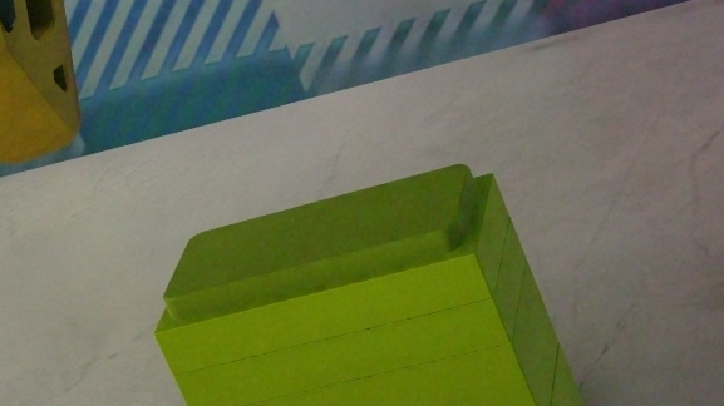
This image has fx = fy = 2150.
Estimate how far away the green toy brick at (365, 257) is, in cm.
40.0
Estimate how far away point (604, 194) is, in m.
0.515
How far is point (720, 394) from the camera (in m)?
0.418
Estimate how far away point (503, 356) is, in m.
0.387
